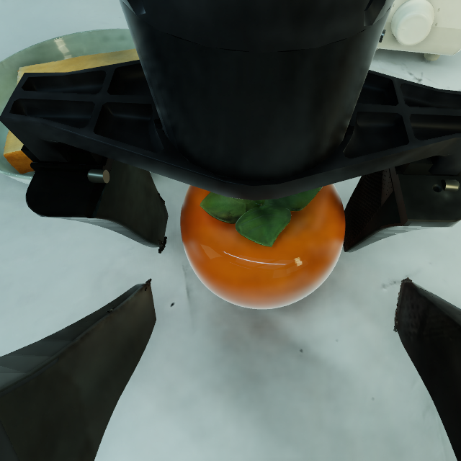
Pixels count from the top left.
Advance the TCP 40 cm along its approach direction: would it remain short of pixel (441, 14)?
No.

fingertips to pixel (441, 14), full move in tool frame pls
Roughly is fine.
It's 14 cm right, 14 cm up and 19 cm forward.

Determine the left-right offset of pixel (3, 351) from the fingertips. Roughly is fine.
Roughly 14 cm left.

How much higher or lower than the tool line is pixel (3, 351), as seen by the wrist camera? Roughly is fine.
Just 4 cm down.

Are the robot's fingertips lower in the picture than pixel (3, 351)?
No.

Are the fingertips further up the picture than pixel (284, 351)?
Yes.

